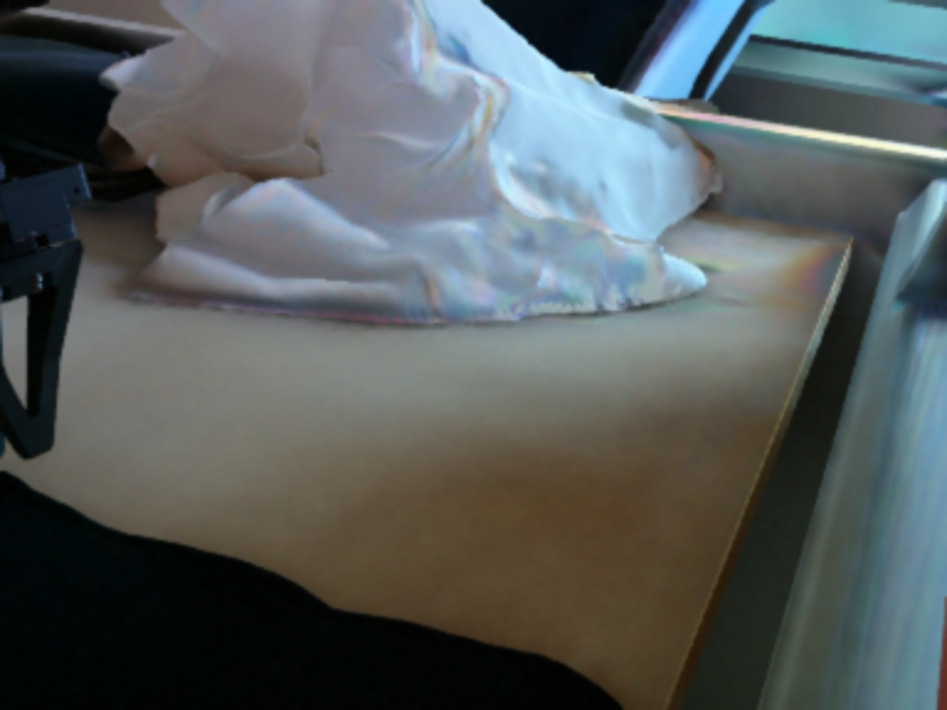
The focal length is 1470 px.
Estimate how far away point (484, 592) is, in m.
0.540
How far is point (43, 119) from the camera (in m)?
1.013
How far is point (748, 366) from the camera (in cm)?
77.9
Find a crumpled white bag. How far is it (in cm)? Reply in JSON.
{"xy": [348, 220], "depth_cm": 84.1}
